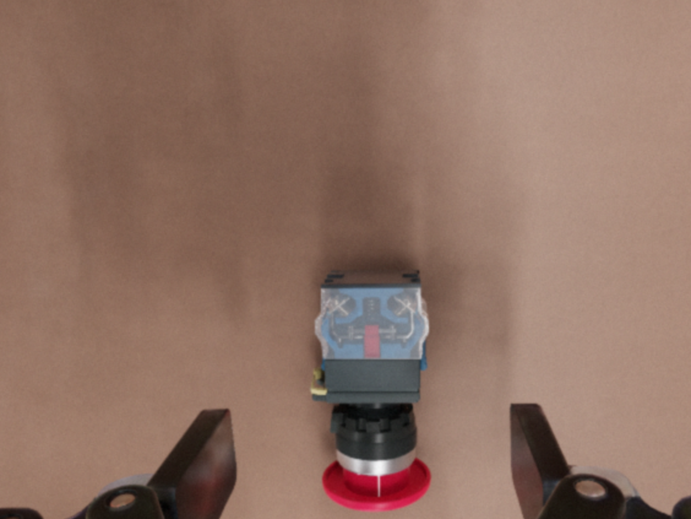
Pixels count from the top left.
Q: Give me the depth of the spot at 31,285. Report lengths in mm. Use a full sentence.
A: From where the picture was taken, the spot at 31,285 is about 231mm away.
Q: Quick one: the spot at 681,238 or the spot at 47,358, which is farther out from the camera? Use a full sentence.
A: Ranking the spot at 47,358 and the spot at 681,238 by depth, the farther comes out as the spot at 47,358.
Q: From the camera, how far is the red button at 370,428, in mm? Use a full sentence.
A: The distance from the camera to the red button at 370,428 comes out to 196mm.
